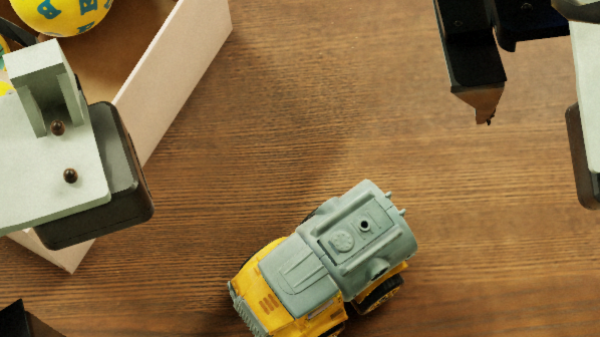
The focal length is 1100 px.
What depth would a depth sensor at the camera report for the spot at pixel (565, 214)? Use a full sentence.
Looking through the camera, the spot at pixel (565, 214) is about 65.5 centimeters away.
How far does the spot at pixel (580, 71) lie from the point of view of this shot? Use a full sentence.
The camera sees the spot at pixel (580, 71) at a depth of 39.3 centimeters.
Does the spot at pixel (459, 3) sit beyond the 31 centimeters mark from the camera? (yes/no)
Yes
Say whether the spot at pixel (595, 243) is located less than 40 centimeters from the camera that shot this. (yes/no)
No
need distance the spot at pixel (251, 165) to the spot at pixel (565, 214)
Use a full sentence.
The direct distance between the spot at pixel (251, 165) and the spot at pixel (565, 214) works out to 18.9 centimeters.
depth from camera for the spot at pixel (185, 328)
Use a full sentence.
In camera coordinates, the spot at pixel (185, 328) has a depth of 63.9 centimeters.
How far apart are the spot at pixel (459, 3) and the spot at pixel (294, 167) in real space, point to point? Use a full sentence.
As the crow flies, the spot at pixel (459, 3) to the spot at pixel (294, 167) is 24.1 centimeters.
